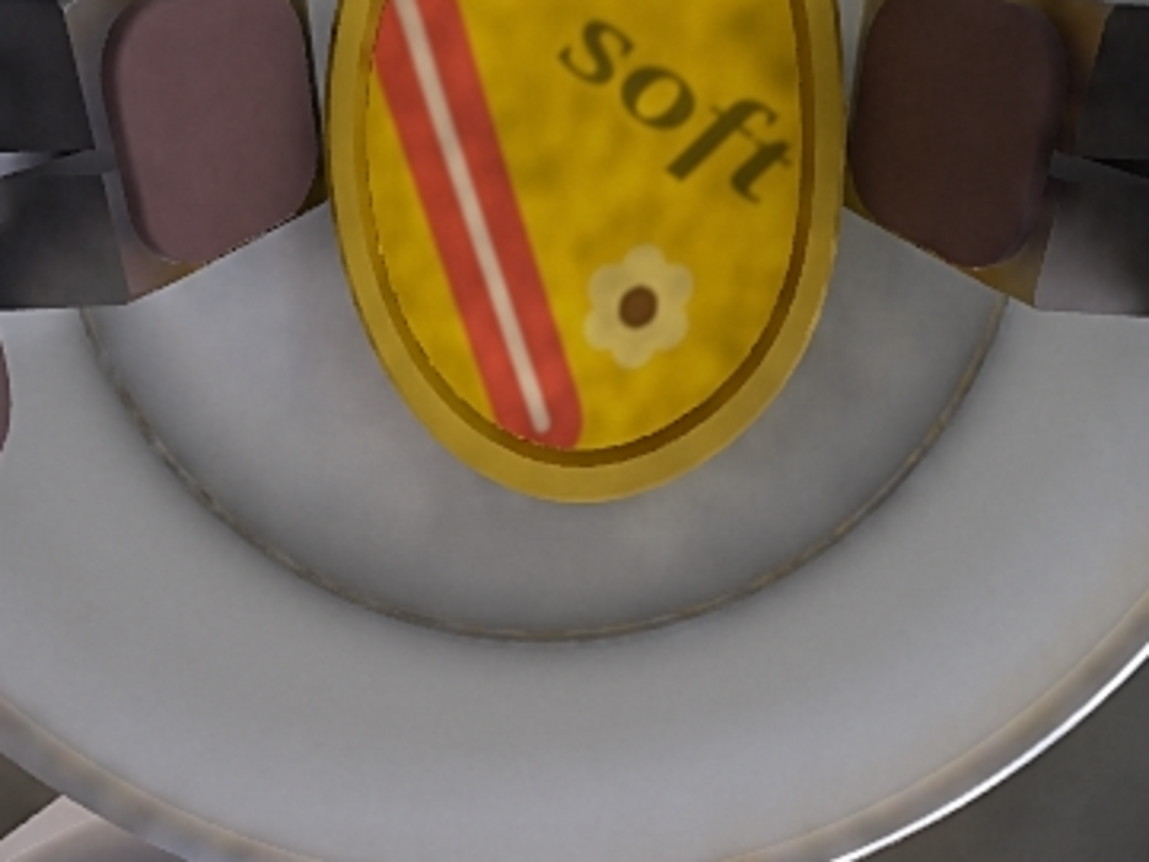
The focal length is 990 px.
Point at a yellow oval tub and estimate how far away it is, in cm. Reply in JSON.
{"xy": [526, 271], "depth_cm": 13.6}
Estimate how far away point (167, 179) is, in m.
0.11
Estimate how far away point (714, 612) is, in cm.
18.9
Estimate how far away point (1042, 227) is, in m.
0.11
